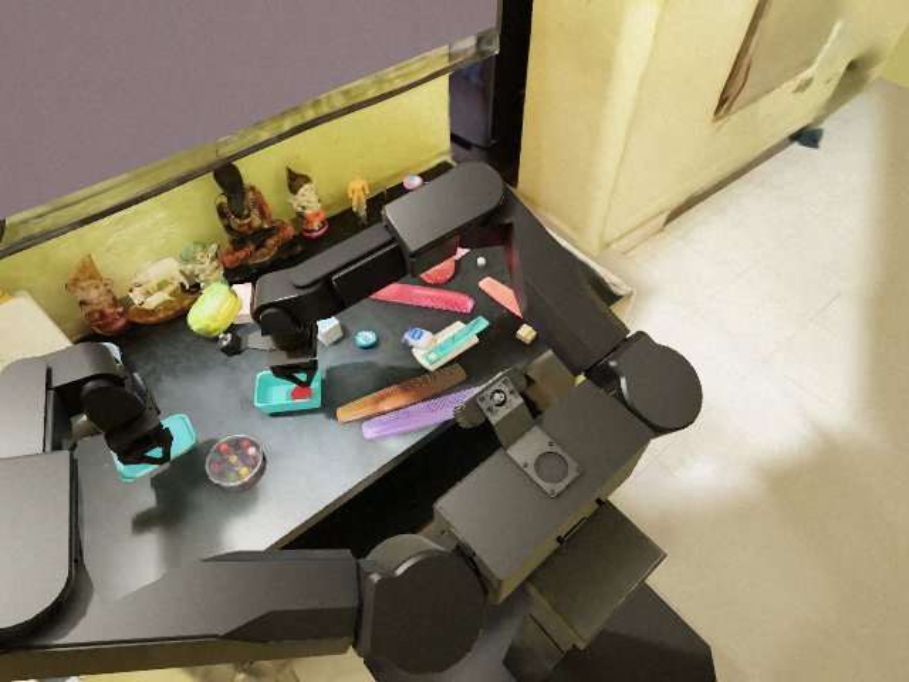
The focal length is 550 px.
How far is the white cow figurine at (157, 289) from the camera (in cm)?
100.8
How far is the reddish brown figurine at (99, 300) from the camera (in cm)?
103.2
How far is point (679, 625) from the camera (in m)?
1.26
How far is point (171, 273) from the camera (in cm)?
103.3
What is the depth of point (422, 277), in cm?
111.2
